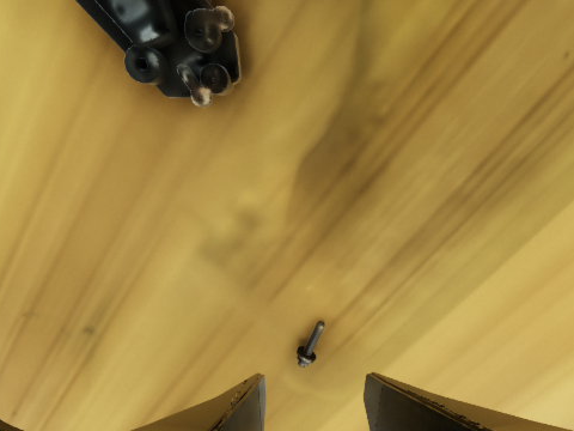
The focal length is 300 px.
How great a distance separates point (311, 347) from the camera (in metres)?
0.151

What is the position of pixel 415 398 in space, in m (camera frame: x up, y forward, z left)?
(-0.038, 0.062, -0.027)

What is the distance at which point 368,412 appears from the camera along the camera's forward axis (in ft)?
0.306

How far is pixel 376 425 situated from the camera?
0.085 metres

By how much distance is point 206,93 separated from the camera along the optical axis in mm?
100

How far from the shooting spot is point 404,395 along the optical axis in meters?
0.065

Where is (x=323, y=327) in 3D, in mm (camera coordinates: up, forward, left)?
(-55, 149, -18)

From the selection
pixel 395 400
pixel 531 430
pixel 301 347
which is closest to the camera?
pixel 531 430

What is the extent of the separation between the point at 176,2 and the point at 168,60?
0.017m

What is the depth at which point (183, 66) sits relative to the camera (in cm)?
9.8

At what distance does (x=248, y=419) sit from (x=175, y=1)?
118mm

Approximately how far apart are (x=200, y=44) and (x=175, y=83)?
0.056 feet

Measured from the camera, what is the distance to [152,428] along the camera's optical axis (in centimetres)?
4.4

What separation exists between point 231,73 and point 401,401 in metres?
0.105

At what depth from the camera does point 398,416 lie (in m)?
0.069

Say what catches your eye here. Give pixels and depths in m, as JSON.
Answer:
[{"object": "short flanged screw", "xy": [305, 359], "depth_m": 0.149}]

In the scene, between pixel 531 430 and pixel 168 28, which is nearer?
pixel 531 430

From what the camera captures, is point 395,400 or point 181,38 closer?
point 395,400
